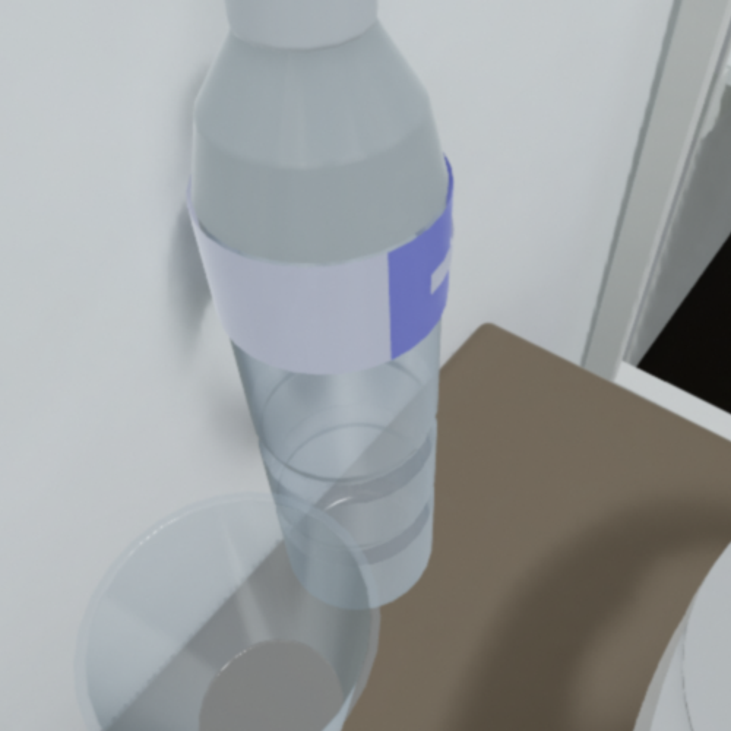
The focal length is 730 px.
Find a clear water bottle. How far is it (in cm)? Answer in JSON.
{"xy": [326, 211], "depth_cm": 15.7}
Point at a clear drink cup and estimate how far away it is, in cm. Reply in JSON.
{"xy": [198, 644], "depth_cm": 27.8}
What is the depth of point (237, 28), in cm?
14.7
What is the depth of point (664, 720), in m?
0.19
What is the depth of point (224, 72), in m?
0.15
